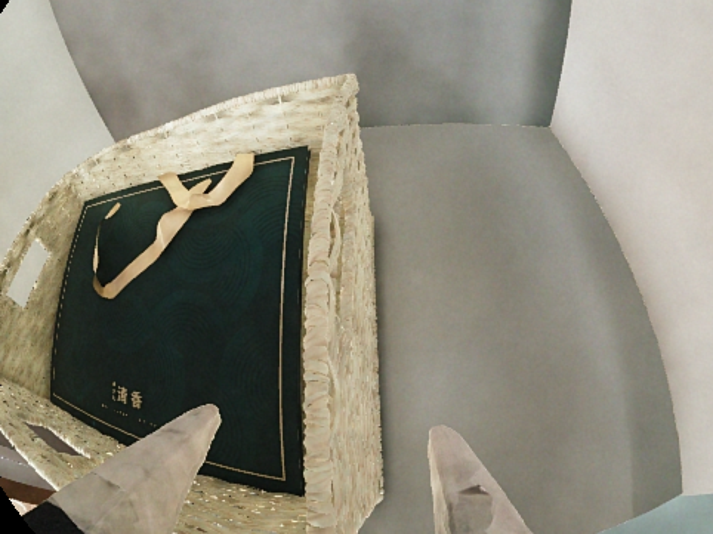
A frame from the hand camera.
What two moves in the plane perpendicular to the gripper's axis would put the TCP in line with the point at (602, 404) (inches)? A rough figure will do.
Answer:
right by 7 inches, down by 3 inches
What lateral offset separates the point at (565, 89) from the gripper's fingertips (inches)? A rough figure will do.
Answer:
right by 10 inches
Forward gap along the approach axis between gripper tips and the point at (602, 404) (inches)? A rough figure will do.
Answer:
~3 inches
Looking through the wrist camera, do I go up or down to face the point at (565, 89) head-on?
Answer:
up
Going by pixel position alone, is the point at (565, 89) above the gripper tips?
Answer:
yes
